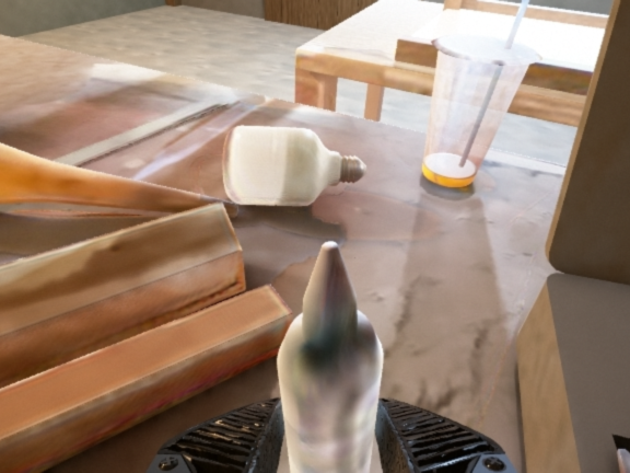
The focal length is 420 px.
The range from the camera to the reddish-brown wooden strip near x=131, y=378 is 219 mm.
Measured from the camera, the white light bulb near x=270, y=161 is 370 mm away.
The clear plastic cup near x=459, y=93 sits 396 mm from the camera.
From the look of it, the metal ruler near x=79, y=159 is 472 mm from the camera.
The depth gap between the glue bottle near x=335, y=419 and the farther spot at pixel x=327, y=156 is 272 mm.
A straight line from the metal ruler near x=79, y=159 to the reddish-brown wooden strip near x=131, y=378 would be 340 mm long.
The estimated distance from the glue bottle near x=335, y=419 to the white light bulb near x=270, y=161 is 280 mm.
